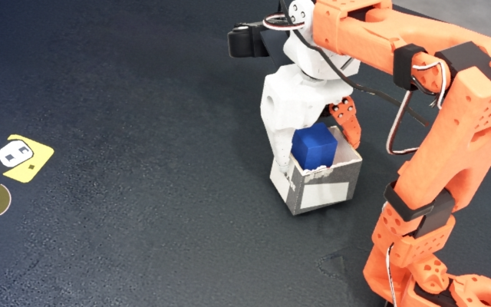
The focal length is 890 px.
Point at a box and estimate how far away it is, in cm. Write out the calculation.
Pixel: (341, 174)
Edges: (281, 195), (357, 153)
Size in pixels = sqrt((357 - 281)^2 + (195 - 153)^2) = 87 px
Real size ≈ 7.8 cm
Depth = focal length * real size / size in pixels = 890 * 7.8 / 87 = 79.8 cm
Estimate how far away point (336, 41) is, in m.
0.64
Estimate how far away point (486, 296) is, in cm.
66.9
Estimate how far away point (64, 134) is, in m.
0.83
